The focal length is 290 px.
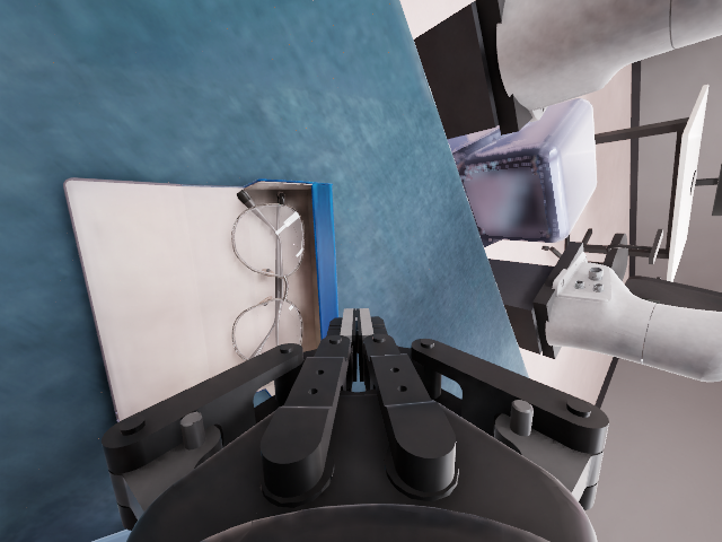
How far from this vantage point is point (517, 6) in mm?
315

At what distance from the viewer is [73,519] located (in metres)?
0.171

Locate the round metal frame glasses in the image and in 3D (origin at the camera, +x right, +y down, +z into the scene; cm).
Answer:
(264, 226), at (-6.7, -3.1, 19.8)

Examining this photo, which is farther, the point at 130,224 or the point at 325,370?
the point at 130,224

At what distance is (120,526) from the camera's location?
186mm

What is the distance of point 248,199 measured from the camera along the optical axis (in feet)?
0.651

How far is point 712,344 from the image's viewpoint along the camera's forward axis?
0.417m

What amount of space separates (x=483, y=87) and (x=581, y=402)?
0.414 meters

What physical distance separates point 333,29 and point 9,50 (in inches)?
7.50

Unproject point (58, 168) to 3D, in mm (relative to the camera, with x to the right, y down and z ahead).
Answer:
(-155, -52, 146)

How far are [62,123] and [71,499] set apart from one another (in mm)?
212

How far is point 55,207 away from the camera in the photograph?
0.147 m

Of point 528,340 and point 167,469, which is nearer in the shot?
point 167,469

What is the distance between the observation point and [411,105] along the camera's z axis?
0.944ft

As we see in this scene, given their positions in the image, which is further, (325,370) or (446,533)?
(325,370)

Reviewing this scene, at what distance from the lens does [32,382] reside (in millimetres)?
151

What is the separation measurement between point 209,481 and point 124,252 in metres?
0.153

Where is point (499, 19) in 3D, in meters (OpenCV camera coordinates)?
(0.157, -0.284, 0.324)
